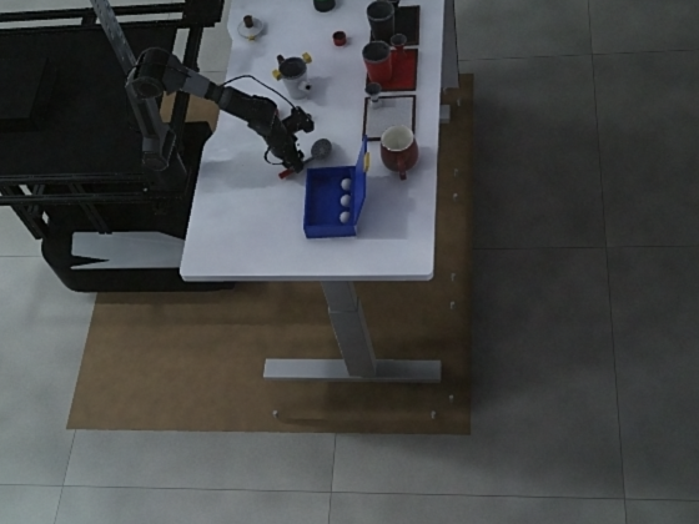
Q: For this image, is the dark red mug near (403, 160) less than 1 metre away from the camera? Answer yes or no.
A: no
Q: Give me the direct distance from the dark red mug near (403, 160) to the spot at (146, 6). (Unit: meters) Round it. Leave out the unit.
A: 1.1
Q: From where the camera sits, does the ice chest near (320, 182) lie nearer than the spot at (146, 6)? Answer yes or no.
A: yes
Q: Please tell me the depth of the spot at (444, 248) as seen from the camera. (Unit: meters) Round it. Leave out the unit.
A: 3.1
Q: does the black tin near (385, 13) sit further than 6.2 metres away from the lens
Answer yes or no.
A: no
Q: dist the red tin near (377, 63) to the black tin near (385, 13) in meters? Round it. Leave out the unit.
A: 0.2
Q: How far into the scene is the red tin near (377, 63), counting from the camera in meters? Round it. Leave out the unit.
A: 2.4
